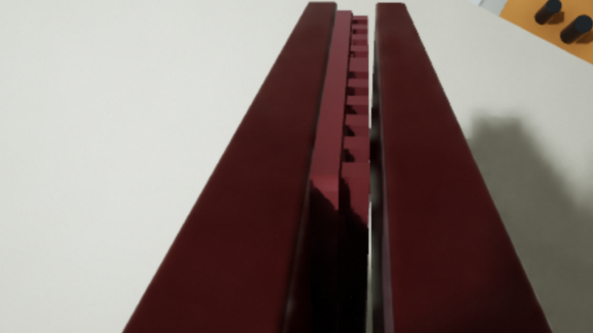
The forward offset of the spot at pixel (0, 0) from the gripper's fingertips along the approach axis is 9.5 cm.
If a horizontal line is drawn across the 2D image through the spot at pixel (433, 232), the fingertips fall above it.
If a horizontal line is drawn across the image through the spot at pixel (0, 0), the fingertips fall below it.
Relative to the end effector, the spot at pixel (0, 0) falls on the left.
